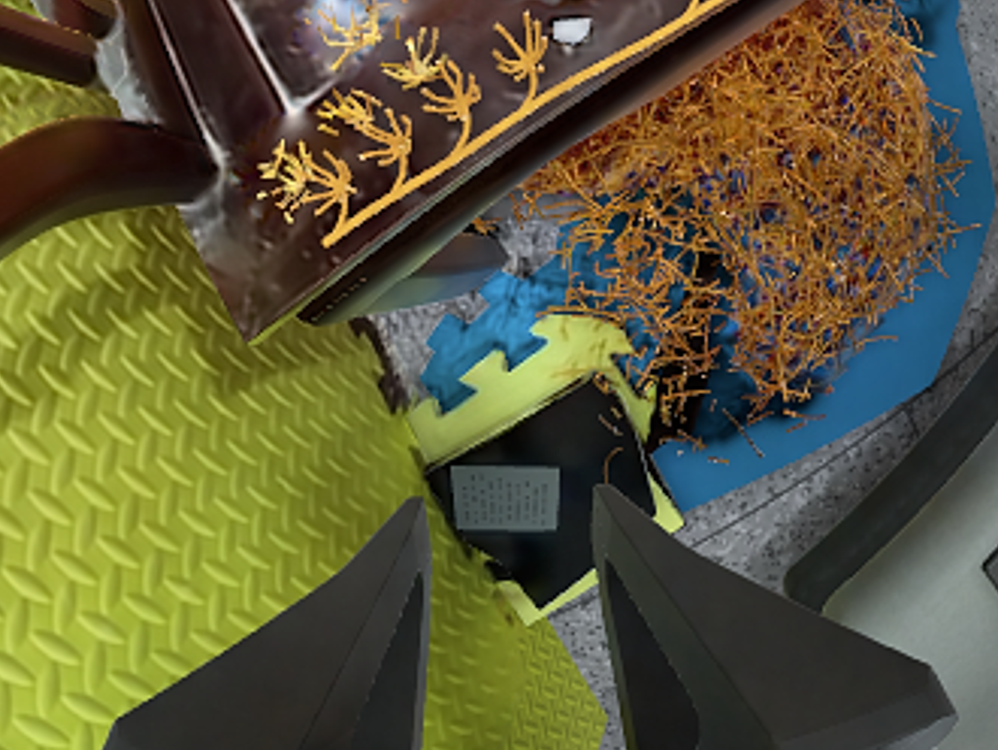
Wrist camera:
<question>The black flat panel seen at column 542, row 545 sideways from the fingers: how far? Use millimetres. Just the number. Count right as positive.</question>
<answer>57</answer>
<question>Find: distance between gripper tips and the spot at pixel column 939, row 536. Use millimetres. Just the number.</question>
<answer>407</answer>
<question>How far does the hand have to reach forward to get level with the black flat panel seen at column 542, row 545? Use millimetres. Just the number.</question>
<answer>306</answer>
<question>how far up or down should you move the gripper, in its own frame, to line up on the black flat panel seen at column 542, row 545? Use millimetres. Just the number. Count down as positive.</question>
<answer>321</answer>
